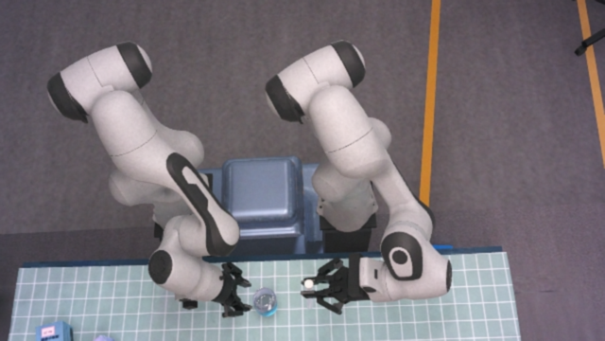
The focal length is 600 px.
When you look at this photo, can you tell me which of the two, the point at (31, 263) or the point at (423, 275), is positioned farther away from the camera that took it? the point at (31, 263)
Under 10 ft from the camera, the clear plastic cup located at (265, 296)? yes
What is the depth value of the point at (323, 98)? 3.8 ft
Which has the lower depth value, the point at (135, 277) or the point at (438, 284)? the point at (438, 284)
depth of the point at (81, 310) 5.6 ft
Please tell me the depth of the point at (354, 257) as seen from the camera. 4.3 ft
